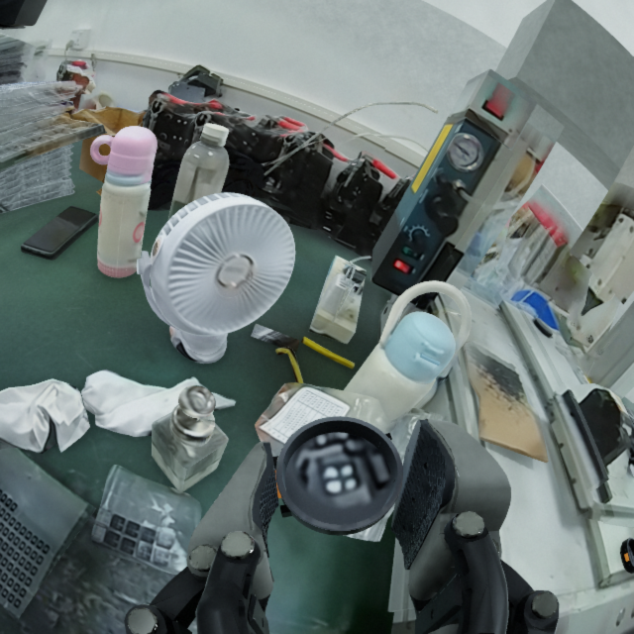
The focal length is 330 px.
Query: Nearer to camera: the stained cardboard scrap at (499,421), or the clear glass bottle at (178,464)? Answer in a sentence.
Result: Of the stained cardboard scrap at (499,421) and the clear glass bottle at (178,464), the camera is closer to the clear glass bottle.
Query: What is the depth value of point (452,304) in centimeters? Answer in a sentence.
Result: From where the picture was taken, point (452,304) is about 46.2 cm away.
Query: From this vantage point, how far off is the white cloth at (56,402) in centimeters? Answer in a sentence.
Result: Along the camera's viewing axis, the white cloth at (56,402) is 23.6 cm out.
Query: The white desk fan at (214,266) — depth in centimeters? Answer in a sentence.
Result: The estimated depth of the white desk fan at (214,266) from the camera is 28.6 cm.
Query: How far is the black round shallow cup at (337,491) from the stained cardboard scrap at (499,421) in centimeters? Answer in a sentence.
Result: From the black round shallow cup at (337,491) to the stained cardboard scrap at (499,421) it is 23.2 cm.
